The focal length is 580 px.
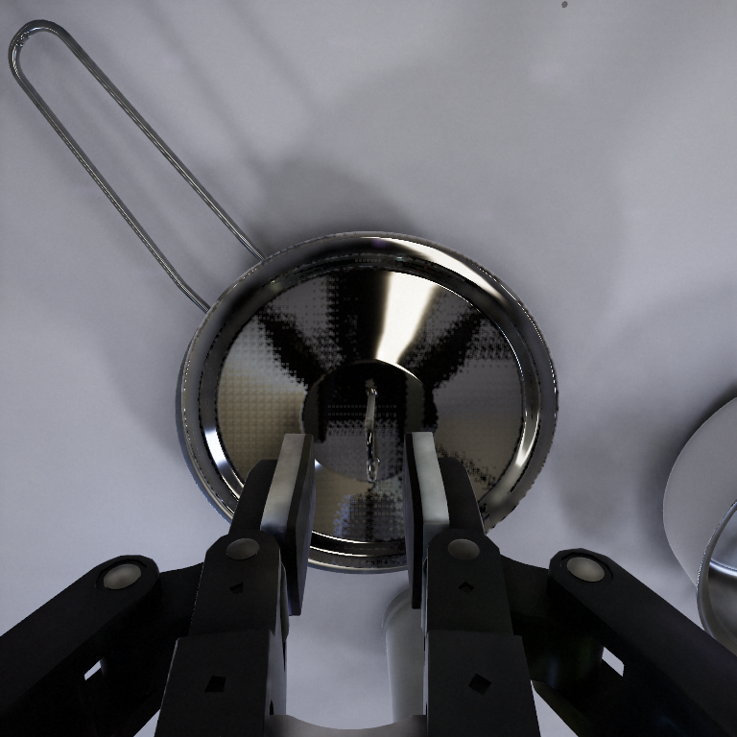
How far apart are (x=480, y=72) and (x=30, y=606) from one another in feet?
0.78

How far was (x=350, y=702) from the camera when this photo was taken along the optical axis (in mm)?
237

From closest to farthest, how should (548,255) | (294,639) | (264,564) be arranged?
(264,564) → (548,255) → (294,639)

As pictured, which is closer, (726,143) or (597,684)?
(597,684)

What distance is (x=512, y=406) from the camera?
15.3cm

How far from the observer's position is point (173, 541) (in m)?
0.21

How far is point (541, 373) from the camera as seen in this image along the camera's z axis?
14.7 cm

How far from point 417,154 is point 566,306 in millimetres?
61

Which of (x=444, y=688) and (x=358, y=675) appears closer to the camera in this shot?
(x=444, y=688)

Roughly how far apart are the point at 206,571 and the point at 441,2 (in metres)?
0.14

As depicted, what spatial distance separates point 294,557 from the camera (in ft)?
0.35

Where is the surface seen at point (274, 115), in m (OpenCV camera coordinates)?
(-0.024, -0.065, 0.151)

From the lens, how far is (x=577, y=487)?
7.67 inches

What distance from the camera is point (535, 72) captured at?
0.479 feet

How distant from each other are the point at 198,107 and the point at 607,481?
16.7cm

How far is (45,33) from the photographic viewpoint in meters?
0.14

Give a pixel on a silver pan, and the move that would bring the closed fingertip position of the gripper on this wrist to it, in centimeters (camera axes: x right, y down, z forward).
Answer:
(14, 42), offset (-7.2, -9.2, -2.0)

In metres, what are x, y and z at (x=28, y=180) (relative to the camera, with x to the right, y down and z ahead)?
(-0.092, -0.051, 0.158)
